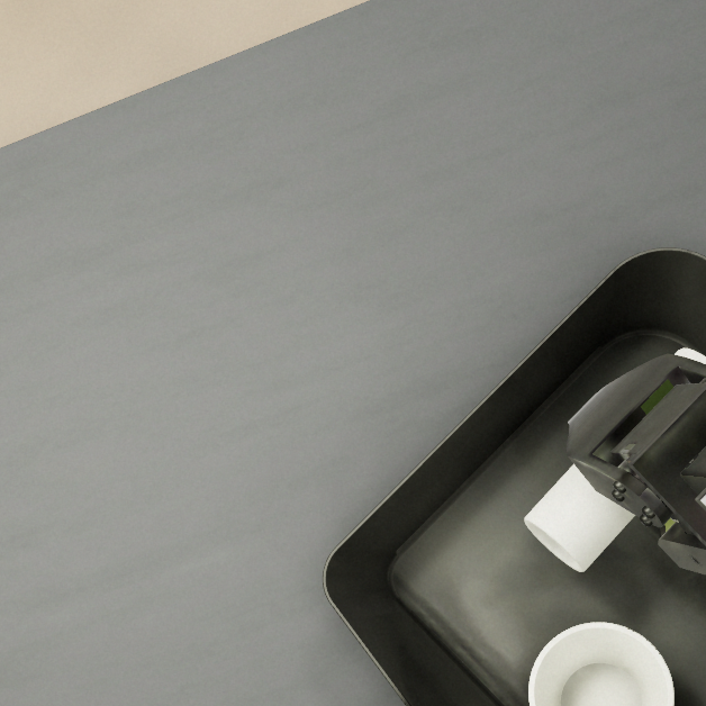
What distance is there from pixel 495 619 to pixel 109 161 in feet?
0.655

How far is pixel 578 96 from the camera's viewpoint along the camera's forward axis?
0.437 meters

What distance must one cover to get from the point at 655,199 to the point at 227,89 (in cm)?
14.6

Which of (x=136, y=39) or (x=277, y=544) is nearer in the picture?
(x=277, y=544)

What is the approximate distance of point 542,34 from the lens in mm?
447

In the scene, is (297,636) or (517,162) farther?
(517,162)

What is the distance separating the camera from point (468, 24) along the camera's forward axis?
453 mm

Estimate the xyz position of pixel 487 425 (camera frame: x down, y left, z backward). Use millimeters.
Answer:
(20, -37, -383)

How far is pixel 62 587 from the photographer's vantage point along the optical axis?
0.410 m

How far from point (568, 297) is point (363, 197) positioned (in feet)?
0.241

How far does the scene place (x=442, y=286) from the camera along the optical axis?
422 millimetres

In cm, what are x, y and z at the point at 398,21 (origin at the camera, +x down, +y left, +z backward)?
(-10.9, -1.5, -45.9)

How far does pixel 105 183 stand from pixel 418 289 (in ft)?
0.373

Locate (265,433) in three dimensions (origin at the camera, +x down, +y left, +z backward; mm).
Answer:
(24, 26, -415)

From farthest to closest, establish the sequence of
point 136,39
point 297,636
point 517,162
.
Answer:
point 136,39 > point 517,162 > point 297,636

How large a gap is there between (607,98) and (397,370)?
11.0 cm

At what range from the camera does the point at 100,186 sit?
0.457 meters

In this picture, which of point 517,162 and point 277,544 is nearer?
point 277,544

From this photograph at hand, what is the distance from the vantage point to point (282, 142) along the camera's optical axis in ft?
1.477

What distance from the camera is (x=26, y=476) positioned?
42.5 centimetres

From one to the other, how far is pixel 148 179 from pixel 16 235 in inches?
1.89

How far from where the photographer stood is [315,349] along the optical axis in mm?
422

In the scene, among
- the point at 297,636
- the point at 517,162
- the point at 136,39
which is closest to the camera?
the point at 297,636
